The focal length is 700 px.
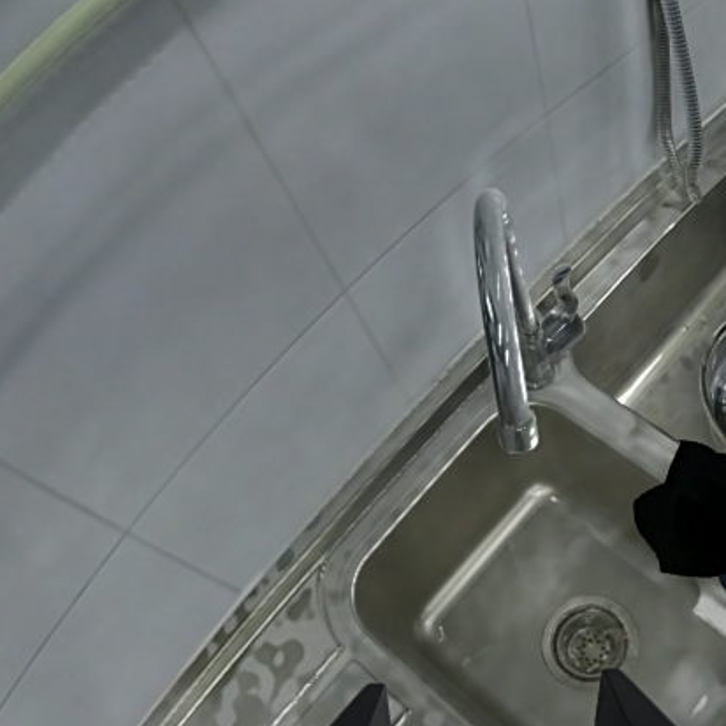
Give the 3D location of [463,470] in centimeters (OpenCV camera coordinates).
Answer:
(10.1, 10.8, 69.1)

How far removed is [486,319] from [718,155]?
599mm

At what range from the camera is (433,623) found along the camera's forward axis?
749 mm

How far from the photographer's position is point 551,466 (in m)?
0.766

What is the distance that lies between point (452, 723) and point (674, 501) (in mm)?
278

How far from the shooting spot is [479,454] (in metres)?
0.698

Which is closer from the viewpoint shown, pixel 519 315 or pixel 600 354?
pixel 519 315

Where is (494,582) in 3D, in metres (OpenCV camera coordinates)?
(0.149, 0.249, 0.754)

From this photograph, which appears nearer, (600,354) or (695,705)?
(695,705)

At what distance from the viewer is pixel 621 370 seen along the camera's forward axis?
0.829 meters

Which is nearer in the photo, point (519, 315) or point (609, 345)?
point (519, 315)

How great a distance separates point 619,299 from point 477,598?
0.377 metres

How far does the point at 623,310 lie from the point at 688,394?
6.55 inches

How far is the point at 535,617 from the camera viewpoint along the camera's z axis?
2.372 feet

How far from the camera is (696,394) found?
822 mm

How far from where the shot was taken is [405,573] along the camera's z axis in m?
0.707

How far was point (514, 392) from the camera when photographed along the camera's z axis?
1.292 ft

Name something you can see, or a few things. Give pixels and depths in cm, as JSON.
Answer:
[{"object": "metal shower hose", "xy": [674, 27], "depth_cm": 53.5}, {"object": "black cloth", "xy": [693, 493], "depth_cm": 55.0}, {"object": "chrome tap spout", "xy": [517, 424], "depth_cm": 40.4}]
